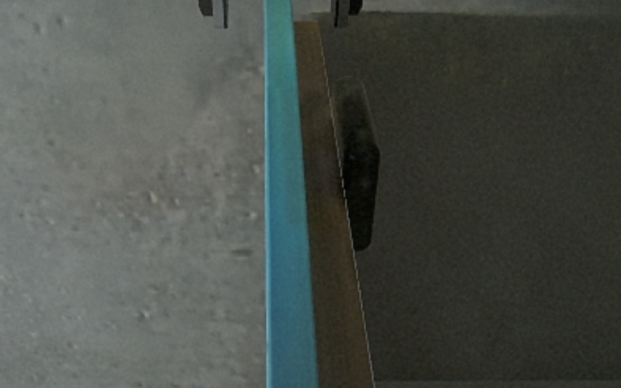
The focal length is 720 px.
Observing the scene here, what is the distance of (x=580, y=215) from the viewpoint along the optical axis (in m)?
0.67

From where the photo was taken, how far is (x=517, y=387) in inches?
29.21

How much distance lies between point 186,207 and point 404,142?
0.20m

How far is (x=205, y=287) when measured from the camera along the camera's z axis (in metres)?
0.70

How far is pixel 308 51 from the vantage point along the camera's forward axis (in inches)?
18.82

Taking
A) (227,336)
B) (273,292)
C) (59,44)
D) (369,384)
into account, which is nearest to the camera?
(273,292)

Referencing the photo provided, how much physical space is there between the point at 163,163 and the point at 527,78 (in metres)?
0.30

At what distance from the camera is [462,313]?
0.73 metres

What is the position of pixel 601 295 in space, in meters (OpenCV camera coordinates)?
(0.285, 0.100, 0.728)

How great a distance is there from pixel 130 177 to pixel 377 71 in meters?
0.23

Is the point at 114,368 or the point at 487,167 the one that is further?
the point at 114,368

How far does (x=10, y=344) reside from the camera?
0.73 metres

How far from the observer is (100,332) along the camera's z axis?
729 mm

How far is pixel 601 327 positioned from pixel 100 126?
53.5 centimetres

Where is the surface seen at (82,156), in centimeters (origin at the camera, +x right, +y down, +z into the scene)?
(-19.3, -3.2, 60.2)

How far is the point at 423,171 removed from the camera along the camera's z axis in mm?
628

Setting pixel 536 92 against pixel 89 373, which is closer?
pixel 536 92

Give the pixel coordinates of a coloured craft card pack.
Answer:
(297, 366)
